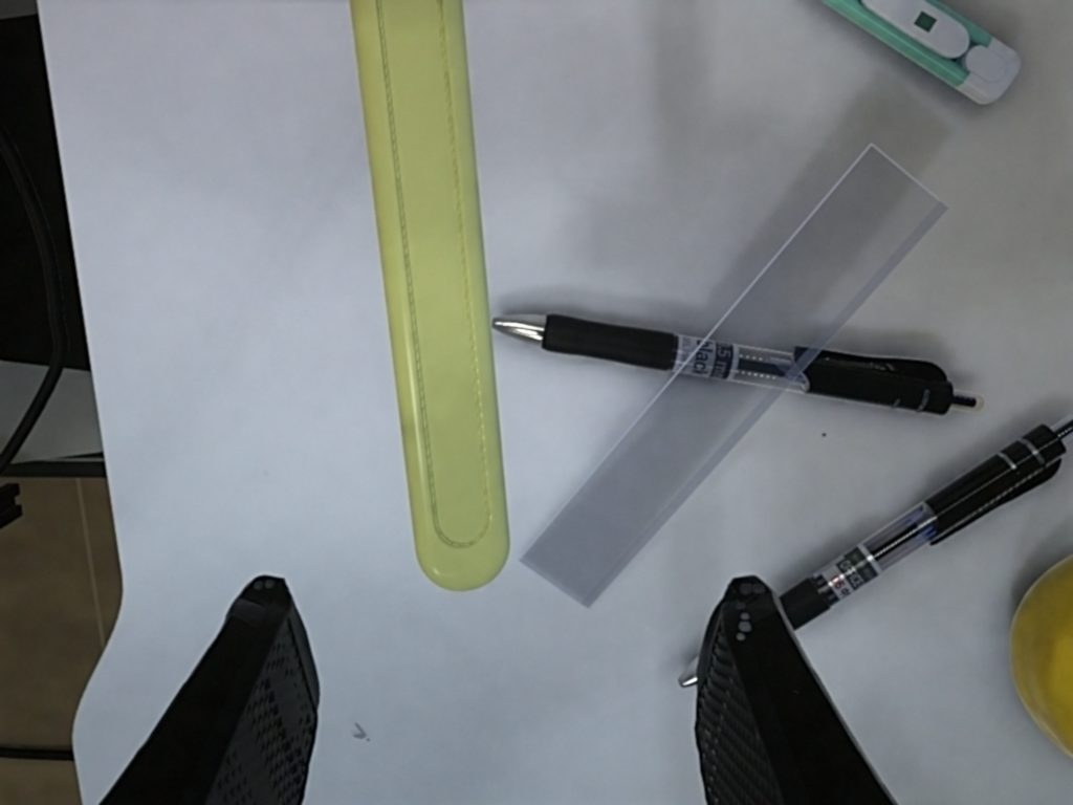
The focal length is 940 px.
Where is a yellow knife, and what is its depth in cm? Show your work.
Position in the image: (422, 205)
Opposite edges: (385, 298), (487, 286)
Apparent size = √((487 - 385)² + (298 - 286)²) = 103 px
Physical size ≈ 1.4 cm
Distance = focal length × physical size / apparent size = 940 × 1.4 / 103 = 12.8 cm
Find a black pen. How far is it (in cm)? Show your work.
Position in the image: (839, 577)
Opposite edges: (920, 503), (944, 539)
Apparent size = √((944 - 920)² + (539 - 503)²) = 43 px
Physical size ≈ 1.4 cm
Distance = focal length × physical size / apparent size = 940 × 1.4 / 43 = 30.6 cm
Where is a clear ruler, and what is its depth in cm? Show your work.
Position in the image: (875, 196)
Opposite edges: (559, 588), (910, 175)
Apparent size = √((910 - 559)² + (588 - 175)²) = 542 px
Physical size ≈ 15.9 cm
Distance = focal length × physical size / apparent size = 940 × 15.9 / 542 = 27.6 cm
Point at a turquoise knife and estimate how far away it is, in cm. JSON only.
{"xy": [976, 69], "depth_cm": 25.3}
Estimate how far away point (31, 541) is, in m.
1.090
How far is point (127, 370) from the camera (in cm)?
28.6
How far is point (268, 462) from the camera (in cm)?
29.2
